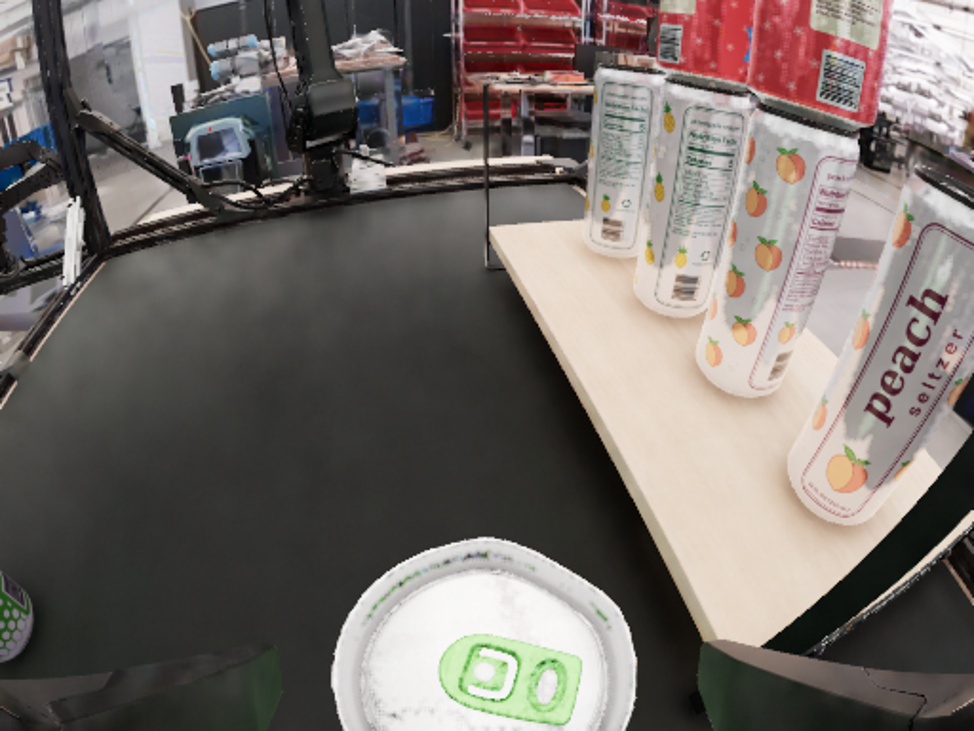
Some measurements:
Is point x=434, y=520 to the gripper's left or to its right?
A) left
B) right
A) left
Lateral offset, tool tip to the white can located at x=858, y=452?
A) left: 15.2 centimeters
B) right: 15.2 centimeters
B) right: 15.2 centimeters
Is the gripper going to be short of the white can located at x=858, y=452 even after moving 9.7 centimeters in the direction it points?
A) No
B) Yes
A) No
How far in front of the tool tip does point x=434, y=520 sit along the approach axis, ignoring sideways offset?
A) 28.0 centimeters
B) 17.3 centimeters
C) 45.2 centimeters
B) 17.3 centimeters
Fingertips: closer than 56 centimeters to point x=824, y=44?
A) Yes
B) No
A) Yes
